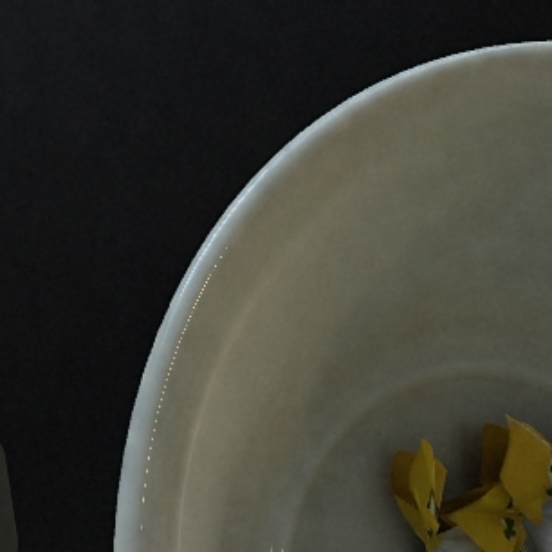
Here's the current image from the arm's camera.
### Guess how far the yellow wrapped candy @ (498, 525) is from the lens. (Unit: mm) Leave out the unit.
207

### The point at (318, 172) and the point at (307, 17): how much farther off is the second one? (Unit: mm) Leave out the unit.
106

### Is the point at (213, 459) more distant from the camera than 400 mm?
no

### Is it the case that the point at (230, 331) is closer to the camera than the point at (269, 107)?
yes

### What is the Euclidean distance between the point at (307, 17) and the yellow wrapped candy @ (498, 525)? (Unit: mm) Leave out the unit.
130

